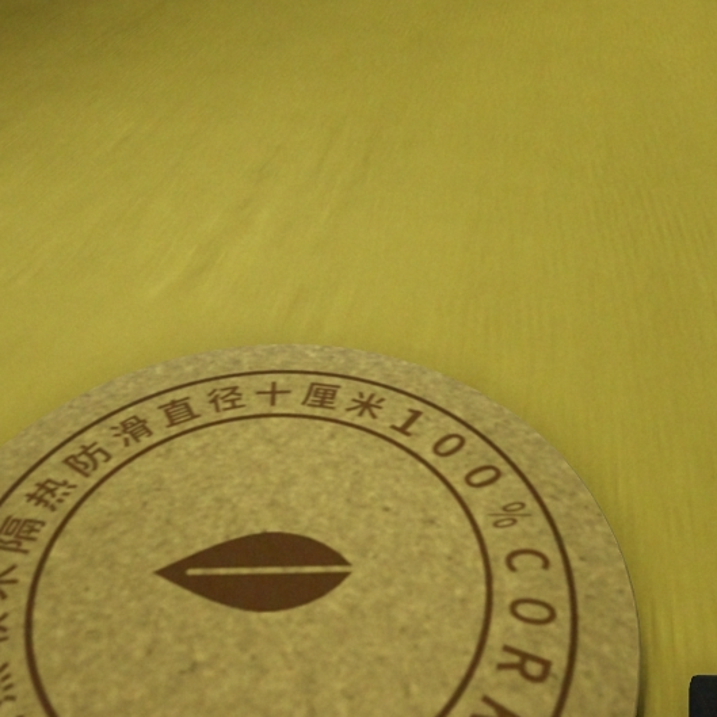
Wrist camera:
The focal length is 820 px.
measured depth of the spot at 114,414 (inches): 5.3
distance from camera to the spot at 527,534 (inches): 4.6
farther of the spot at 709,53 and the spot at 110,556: spot at 709,53
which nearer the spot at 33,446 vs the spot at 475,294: spot at 33,446
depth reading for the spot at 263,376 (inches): 5.6
